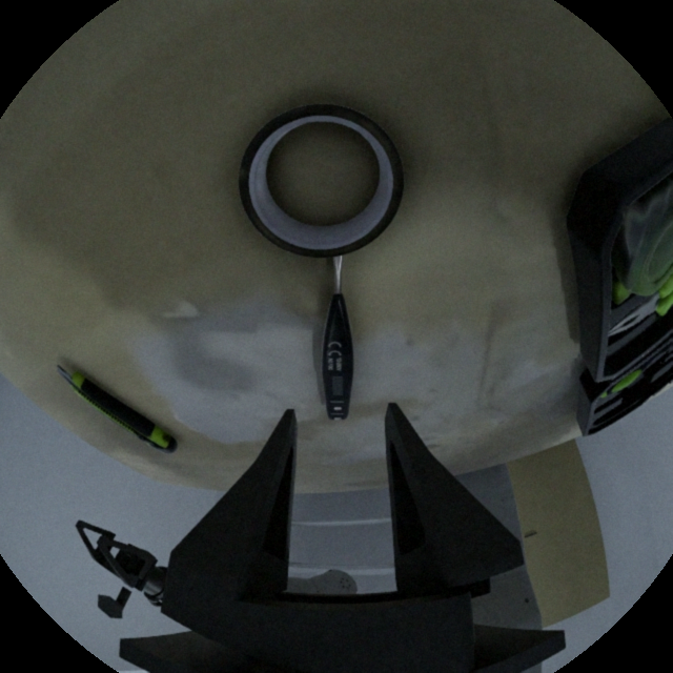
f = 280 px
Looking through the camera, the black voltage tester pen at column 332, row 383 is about 5.9 in away.
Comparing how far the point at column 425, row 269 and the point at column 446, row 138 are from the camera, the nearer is the point at column 446, row 138.
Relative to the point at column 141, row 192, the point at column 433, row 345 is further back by 2.5 in.
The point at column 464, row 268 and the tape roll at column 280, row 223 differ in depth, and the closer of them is the tape roll at column 280, row 223.
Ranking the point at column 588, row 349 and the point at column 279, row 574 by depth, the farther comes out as the point at column 588, row 349.
